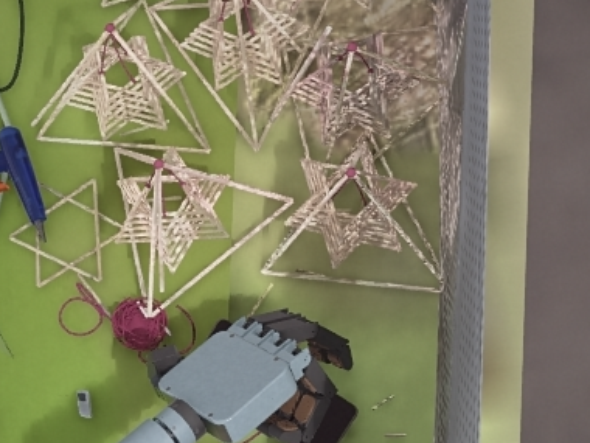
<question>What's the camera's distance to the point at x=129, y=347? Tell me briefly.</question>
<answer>Approximately 4.7 ft.</answer>
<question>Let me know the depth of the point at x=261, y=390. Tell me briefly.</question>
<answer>I'd estimate 4.1 ft.</answer>
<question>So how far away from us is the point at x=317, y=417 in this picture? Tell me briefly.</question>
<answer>Roughly 4.3 ft from the viewpoint.</answer>
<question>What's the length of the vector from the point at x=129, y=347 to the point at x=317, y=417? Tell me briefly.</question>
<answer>I'd say 0.8 ft.</answer>
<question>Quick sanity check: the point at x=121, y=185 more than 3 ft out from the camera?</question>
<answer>Yep</answer>
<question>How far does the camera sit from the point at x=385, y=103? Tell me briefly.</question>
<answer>4.8 ft or so.</answer>
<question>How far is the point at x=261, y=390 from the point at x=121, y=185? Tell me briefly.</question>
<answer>My estimate is 1.0 ft.</answer>
